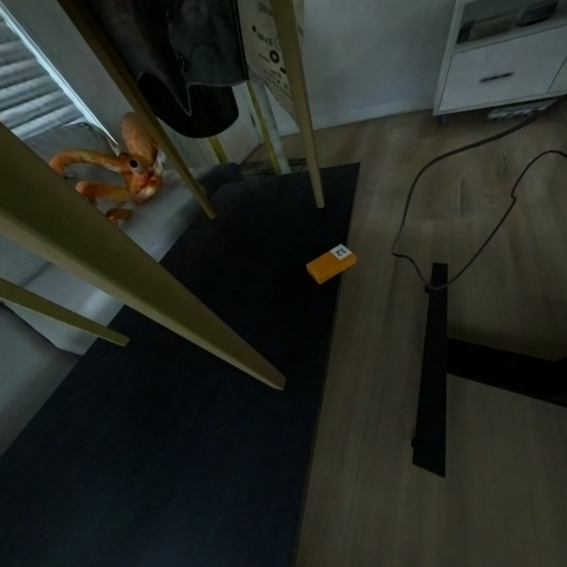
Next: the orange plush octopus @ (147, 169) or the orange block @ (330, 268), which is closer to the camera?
The orange block.
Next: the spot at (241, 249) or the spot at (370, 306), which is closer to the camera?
The spot at (241, 249).
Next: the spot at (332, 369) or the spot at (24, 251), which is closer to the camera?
The spot at (332, 369).
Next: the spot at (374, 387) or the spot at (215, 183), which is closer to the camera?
The spot at (374, 387).
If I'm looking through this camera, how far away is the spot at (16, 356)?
592 millimeters.
